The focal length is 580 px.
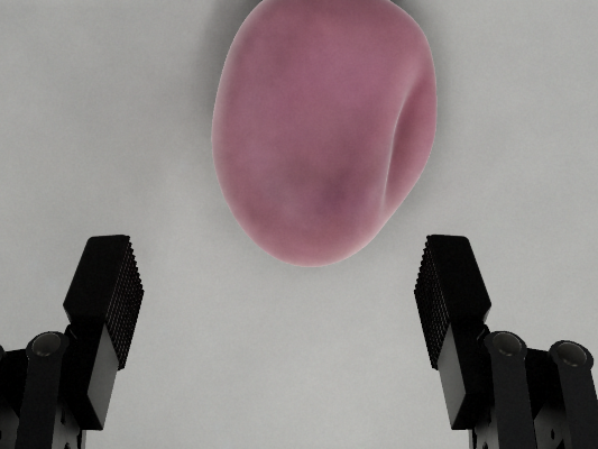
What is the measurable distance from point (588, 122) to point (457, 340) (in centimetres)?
10.8

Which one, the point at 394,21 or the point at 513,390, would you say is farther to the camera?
the point at 394,21

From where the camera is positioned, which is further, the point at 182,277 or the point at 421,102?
the point at 182,277

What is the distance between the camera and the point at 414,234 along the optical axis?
0.622ft

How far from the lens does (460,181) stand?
183mm

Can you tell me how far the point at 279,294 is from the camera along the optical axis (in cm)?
19.8

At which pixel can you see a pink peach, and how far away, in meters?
(325, 155), 0.130 meters

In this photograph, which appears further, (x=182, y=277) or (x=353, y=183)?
(x=182, y=277)

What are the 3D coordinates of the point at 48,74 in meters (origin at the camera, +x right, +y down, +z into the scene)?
(-0.074, -0.044, 0.171)

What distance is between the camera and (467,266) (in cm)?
11.0

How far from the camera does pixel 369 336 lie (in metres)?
0.20

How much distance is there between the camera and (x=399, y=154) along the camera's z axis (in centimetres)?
15.5

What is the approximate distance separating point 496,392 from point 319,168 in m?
0.06

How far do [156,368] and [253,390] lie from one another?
0.117ft

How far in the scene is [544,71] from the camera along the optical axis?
0.17m

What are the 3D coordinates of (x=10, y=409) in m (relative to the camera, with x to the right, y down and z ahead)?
(-0.049, 0.031, 0.098)

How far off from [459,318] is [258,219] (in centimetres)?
5.7

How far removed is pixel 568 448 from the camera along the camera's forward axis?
87 millimetres
